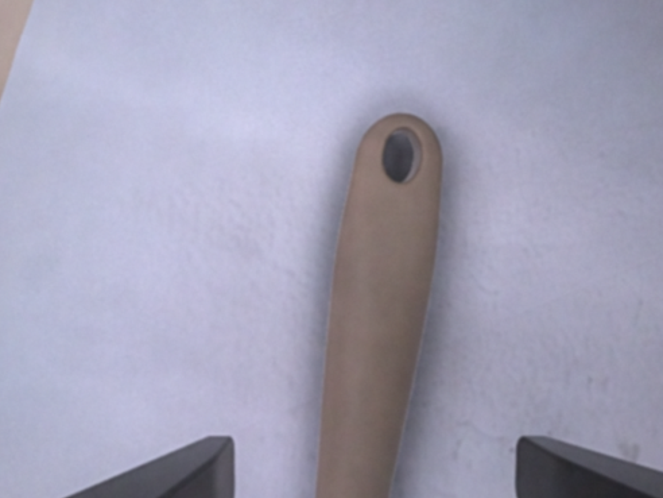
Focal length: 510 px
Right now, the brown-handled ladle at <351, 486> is 40 mm from the gripper tips.
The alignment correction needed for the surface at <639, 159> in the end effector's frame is 72 mm right and 57 mm up.
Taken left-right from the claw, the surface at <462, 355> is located 28 mm right.
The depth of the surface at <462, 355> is 135 mm.
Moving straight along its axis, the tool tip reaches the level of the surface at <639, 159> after 52 mm.
